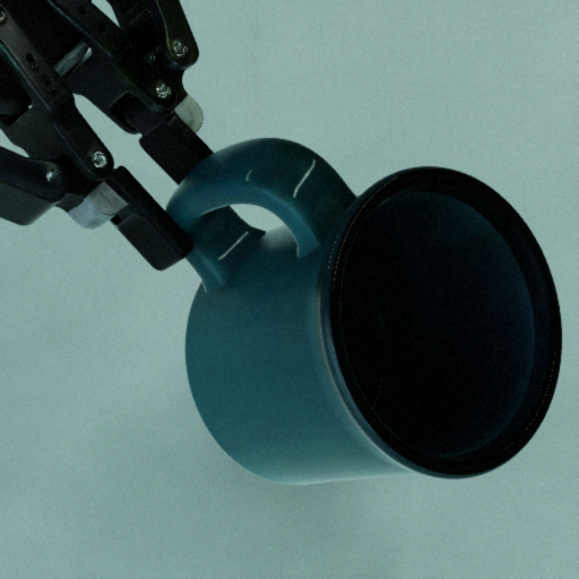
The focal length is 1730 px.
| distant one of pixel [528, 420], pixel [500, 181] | pixel [500, 181] |
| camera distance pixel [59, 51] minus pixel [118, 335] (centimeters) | -13 |
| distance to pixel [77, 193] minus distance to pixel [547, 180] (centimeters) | -20 |
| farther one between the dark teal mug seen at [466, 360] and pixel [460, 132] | pixel [460, 132] |
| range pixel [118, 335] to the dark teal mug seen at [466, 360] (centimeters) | 17 |
